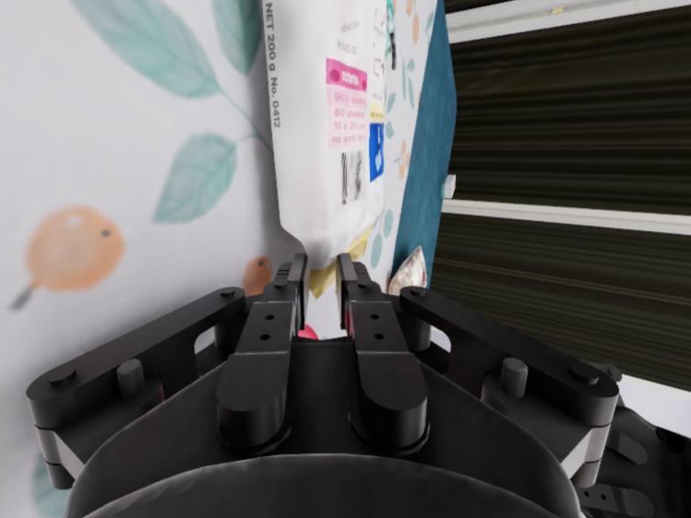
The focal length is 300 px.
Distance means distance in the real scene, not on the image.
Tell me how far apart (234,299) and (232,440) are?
2.16 inches

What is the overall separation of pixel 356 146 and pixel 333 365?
10.4 centimetres

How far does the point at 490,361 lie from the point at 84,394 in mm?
97

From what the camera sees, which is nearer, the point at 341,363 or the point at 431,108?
the point at 341,363

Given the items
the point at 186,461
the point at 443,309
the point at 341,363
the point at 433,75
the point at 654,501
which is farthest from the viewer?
the point at 433,75

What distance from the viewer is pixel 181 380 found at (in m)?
0.09

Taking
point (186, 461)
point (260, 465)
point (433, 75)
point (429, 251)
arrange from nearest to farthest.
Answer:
1. point (260, 465)
2. point (186, 461)
3. point (433, 75)
4. point (429, 251)

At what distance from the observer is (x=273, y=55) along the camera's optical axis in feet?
0.36

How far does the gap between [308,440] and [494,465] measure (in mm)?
31

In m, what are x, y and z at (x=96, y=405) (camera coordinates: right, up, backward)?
(-0.057, -0.032, -0.069)

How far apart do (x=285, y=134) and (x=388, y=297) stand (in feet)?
0.26

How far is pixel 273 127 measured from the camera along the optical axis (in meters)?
0.12

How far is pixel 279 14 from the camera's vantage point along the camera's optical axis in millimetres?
103

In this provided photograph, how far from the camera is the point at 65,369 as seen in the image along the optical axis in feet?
0.22

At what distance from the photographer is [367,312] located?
8.8cm

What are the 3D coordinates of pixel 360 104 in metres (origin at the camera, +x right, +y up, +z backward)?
(0.006, 0.076, -0.139)

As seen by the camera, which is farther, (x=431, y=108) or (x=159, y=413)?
(x=431, y=108)

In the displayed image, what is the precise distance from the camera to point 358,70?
133 mm

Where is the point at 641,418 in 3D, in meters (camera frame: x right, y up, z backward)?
(0.197, -0.103, -0.237)

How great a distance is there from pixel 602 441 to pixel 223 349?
4.06 inches

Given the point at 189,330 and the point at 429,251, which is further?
the point at 429,251

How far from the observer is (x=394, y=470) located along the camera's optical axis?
2.7cm

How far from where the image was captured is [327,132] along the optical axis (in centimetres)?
12.0
